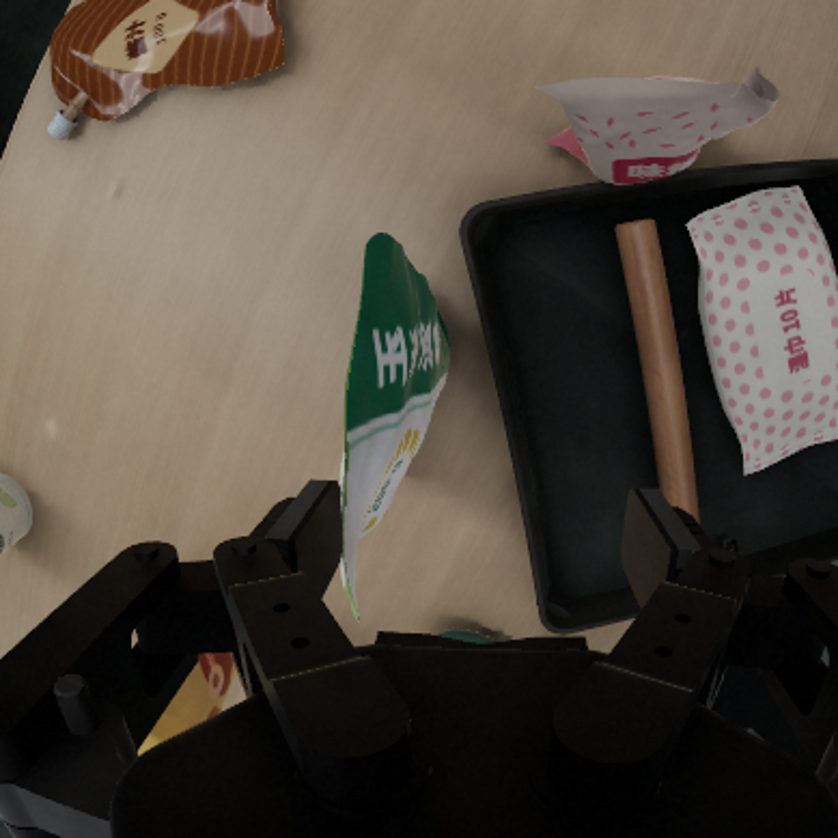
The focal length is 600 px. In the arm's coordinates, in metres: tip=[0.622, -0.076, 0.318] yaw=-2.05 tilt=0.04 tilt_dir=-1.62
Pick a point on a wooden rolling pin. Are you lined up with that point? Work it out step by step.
Wooden rolling pin: pixel (658, 350)
Going straight down, the gripper lands at: (471, 369)
Error right in the picture ≈ 0.112 m
Error up in the picture ≈ 0.020 m
Picture right, in the arm's axes = (cos(yaw), sin(yaw)) = (cos(-2.05), sin(-2.05)) = (-0.461, -0.887)
Picture up, in the arm's axes = (-sin(yaw), cos(yaw)) = (0.887, -0.461)
Move = error right × picture right + error up × picture up = 0.112 × (-0.461, -0.887) + 0.020 × (0.887, -0.461) = (-0.034, -0.109) m
Target = tip + move = (0.622, -0.076) + (-0.034, -0.109) = (0.588, -0.185) m
Distance to move = √((-0.034)² + (-0.109)²) = 0.114 m
Lined up (within 0.02 m)? 0.114 ≥ 0.02, so no
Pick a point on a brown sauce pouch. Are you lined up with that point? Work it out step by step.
Brown sauce pouch: pixel (110, 65)
Going straight down, the gripper lands at: (471, 369)
Error right in the picture ≈ -0.253 m
Error up in the picture ≈ 0.216 m
Picture right, in the arm's axes = (cos(yaw), sin(yaw)) = (cos(-2.05), sin(-2.05)) = (-0.461, -0.887)
Picture up, in the arm's axes = (-sin(yaw), cos(yaw)) = (0.887, -0.461)
Move = error right × picture right + error up × picture up = -0.253 × (-0.461, -0.887) + 0.216 × (0.887, -0.461) = (0.308, 0.125) m
Target = tip + move = (0.622, -0.076) + (0.308, 0.125) = (0.930, 0.049) m
Distance to move = √(0.308² + 0.125²) = 0.332 m
Lined up (within 0.02 m)? 0.332 ≥ 0.02, so no
